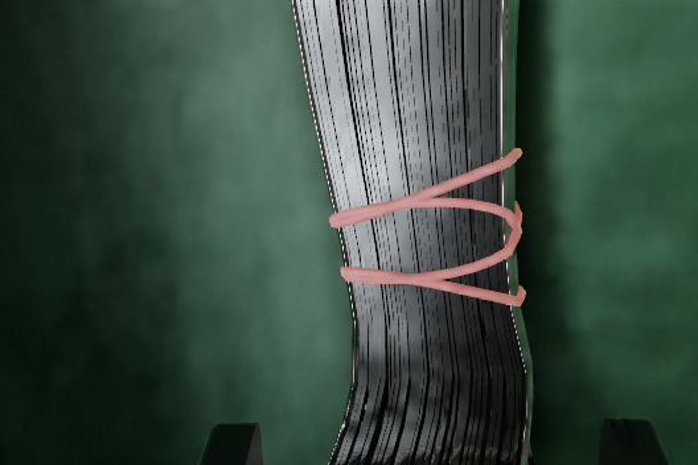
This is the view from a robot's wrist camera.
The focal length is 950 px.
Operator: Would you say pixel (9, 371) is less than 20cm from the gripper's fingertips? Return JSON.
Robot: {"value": true}
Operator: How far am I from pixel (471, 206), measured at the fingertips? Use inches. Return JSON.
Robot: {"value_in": 1.6}
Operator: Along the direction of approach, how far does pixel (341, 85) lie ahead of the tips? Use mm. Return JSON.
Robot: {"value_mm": 33}
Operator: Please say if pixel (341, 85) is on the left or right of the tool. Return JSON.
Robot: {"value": "left"}
